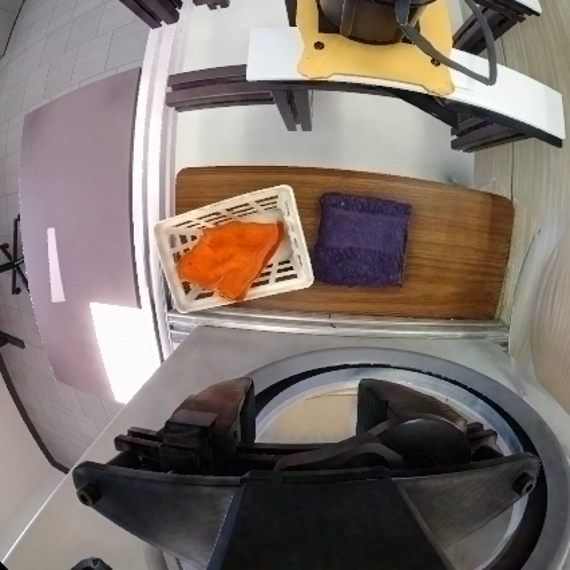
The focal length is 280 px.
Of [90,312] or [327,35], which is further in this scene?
[90,312]

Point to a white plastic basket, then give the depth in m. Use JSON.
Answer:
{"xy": [166, 257], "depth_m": 0.282}

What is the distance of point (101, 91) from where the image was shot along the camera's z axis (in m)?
0.40

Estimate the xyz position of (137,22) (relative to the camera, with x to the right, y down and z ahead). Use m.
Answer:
(-0.841, -1.443, 0.908)

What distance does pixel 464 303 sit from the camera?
0.31 meters

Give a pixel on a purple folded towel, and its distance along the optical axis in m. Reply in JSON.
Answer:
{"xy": [361, 250], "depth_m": 0.299}

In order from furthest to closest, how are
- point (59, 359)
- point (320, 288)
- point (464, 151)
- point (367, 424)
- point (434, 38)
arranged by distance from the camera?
point (59, 359)
point (464, 151)
point (320, 288)
point (434, 38)
point (367, 424)

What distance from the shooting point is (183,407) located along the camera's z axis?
2.59 inches

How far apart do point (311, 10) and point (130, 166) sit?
0.42 metres

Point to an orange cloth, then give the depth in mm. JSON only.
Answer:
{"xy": [246, 245], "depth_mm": 315}

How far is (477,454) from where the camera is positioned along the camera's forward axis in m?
0.05

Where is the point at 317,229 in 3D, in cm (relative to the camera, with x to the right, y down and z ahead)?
(3.6, -6.2, 30.7)

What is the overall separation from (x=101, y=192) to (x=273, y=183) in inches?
15.65

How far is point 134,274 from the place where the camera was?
19.93 inches

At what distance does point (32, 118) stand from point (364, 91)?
795 mm

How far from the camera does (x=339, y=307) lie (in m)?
0.34

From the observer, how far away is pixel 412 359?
219 mm

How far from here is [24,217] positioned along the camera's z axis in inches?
19.73

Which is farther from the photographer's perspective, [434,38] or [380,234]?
[380,234]

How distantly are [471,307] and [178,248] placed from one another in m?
0.37
